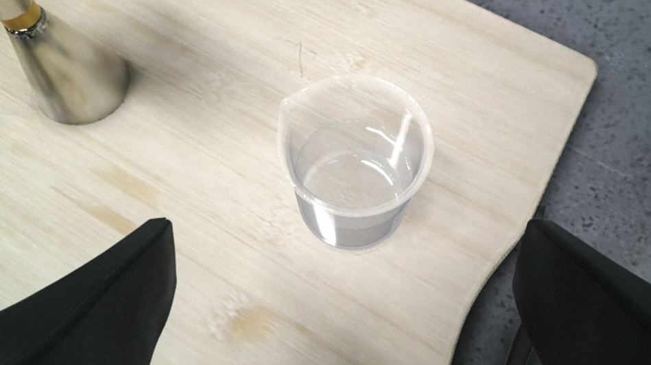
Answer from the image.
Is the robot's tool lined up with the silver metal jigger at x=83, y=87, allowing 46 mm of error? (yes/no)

no

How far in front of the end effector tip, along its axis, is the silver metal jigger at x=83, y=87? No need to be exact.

10 cm along the approach axis.

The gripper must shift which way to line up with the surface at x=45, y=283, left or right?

Hmm, left.

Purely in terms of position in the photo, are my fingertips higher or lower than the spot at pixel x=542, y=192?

In the photo, the fingertips appear lower than the spot at pixel x=542, y=192.

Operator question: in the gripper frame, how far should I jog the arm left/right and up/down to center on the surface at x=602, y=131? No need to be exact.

Shift 13 cm right and 2 cm down.

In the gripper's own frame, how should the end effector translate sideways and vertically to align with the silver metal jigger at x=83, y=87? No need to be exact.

Go 11 cm left and 1 cm up.

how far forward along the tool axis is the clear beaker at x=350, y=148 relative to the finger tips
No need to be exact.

I'd say 7 cm.

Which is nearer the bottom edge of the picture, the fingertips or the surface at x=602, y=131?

The fingertips are closer to the bottom edge than the surface at x=602, y=131.

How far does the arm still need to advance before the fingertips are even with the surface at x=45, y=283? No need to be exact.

Something like 5 cm.

